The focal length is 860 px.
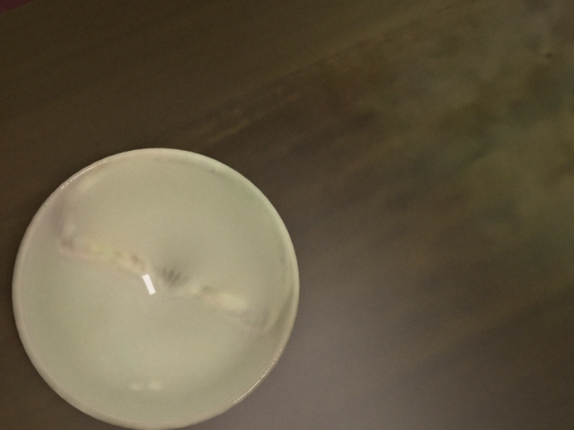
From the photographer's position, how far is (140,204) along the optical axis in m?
0.36

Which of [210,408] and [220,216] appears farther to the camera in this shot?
[220,216]

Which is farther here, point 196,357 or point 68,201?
point 196,357

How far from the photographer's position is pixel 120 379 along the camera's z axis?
348 millimetres

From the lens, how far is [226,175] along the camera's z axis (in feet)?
1.11

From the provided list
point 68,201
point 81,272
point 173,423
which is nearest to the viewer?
point 173,423

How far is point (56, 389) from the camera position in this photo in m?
0.31

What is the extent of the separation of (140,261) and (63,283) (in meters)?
0.04

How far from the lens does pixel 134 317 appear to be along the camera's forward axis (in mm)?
365

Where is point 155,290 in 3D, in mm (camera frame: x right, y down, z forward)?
(-57, 33, 370)

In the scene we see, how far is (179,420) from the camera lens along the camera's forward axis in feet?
1.03

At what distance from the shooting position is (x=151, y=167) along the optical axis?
1.126 ft

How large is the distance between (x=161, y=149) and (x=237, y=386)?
0.10m

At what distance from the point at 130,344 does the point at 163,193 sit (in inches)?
2.55

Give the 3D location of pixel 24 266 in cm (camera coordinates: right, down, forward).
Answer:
(-9.8, 1.9, 32.1)

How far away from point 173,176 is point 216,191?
19 millimetres

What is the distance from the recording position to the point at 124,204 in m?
0.36
